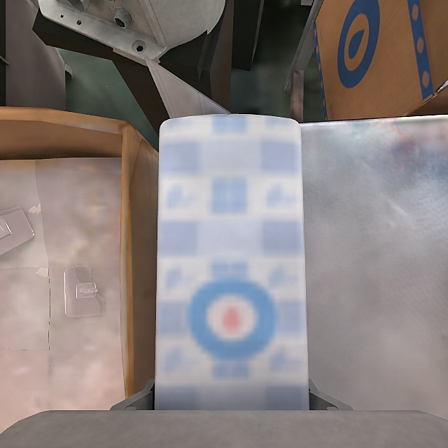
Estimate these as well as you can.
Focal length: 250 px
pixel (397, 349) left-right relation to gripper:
Right.
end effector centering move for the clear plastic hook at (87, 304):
16.1cm left / 2.8cm up.
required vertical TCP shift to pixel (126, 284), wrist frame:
6.5cm up.
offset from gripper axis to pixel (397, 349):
19.6cm right / 2.4cm down.
